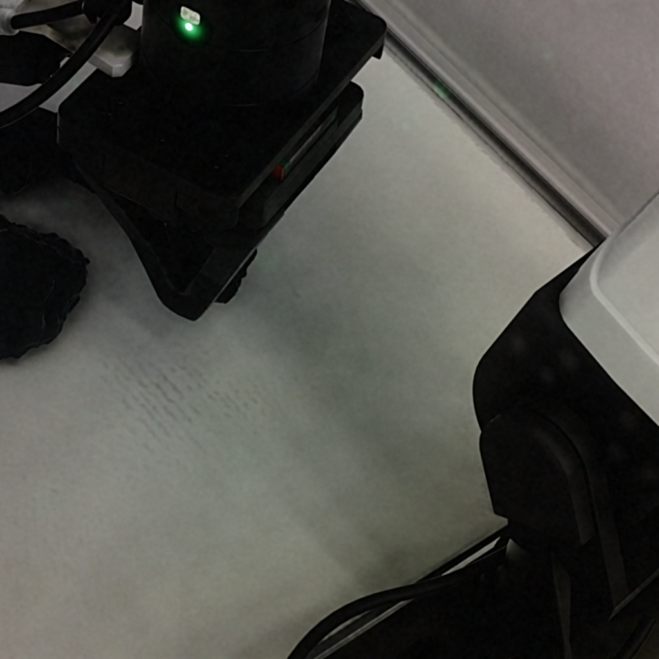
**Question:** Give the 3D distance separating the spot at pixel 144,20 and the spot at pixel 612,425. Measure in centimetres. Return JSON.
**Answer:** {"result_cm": 19.2}

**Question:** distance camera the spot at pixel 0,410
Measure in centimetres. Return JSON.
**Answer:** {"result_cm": 67.8}

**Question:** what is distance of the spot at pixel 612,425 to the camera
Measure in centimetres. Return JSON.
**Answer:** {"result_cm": 51.7}

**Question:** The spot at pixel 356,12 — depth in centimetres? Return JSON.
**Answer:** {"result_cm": 63.9}

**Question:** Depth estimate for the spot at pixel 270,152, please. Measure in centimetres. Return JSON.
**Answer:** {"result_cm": 59.1}

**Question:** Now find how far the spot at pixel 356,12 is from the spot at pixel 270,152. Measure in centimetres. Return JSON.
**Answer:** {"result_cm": 7.4}

